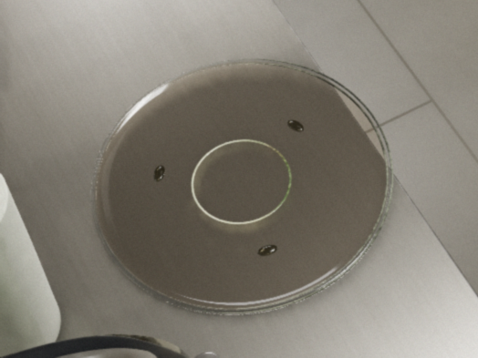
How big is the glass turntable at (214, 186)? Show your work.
Actual size ≈ 26.4 cm
Endpoints: (91, 186), (393, 186)
Apparent size = 393 - 91 = 302 px
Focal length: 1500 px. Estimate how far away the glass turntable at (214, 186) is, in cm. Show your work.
Distance = focal length × actual size / apparent size = 1500 × 26.4 / 302 = 131.1 cm
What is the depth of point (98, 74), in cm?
139.2
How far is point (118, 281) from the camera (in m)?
1.266
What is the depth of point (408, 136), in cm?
237.7
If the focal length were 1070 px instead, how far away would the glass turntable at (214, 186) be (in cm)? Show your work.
Distance = focal length × actual size / apparent size = 1070 × 26.4 / 302 = 93.5 cm
